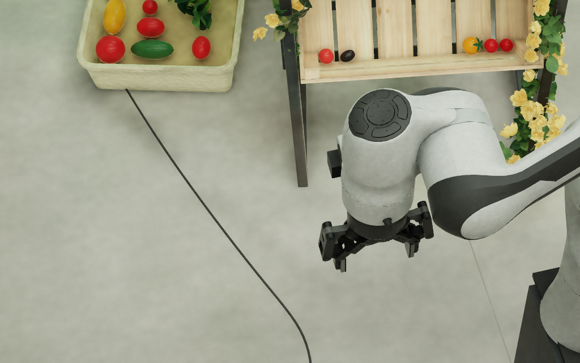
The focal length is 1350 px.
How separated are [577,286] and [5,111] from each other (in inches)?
58.20

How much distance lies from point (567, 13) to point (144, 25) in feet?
3.073

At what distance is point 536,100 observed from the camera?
2.570 m

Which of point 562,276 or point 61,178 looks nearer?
point 562,276

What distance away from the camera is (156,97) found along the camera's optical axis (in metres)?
2.925

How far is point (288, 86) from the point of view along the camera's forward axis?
8.138 feet

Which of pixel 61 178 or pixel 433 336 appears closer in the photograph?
pixel 433 336

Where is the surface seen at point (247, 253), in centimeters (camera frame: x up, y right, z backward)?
(-14.5, -8.6, -270.0)

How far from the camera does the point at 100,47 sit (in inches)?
114.09

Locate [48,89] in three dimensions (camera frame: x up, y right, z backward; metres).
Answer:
(0.201, -0.530, -2.953)

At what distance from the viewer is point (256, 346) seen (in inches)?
101.84

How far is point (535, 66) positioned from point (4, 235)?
1123mm

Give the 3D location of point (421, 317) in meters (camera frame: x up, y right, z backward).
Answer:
(-0.263, 0.254, -2.601)

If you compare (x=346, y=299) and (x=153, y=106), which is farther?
(x=153, y=106)

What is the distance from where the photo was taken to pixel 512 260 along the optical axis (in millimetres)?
2659

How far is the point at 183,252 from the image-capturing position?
8.890 feet

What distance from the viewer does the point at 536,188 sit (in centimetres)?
149.2

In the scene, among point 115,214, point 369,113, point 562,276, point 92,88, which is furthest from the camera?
point 92,88

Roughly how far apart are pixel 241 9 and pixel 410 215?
4.277 ft

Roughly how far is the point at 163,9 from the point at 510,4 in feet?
2.795

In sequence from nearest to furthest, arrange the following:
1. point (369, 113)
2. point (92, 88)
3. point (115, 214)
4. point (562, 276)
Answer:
point (369, 113) < point (562, 276) < point (115, 214) < point (92, 88)

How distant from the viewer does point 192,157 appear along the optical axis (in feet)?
9.301

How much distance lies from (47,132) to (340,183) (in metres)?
0.644
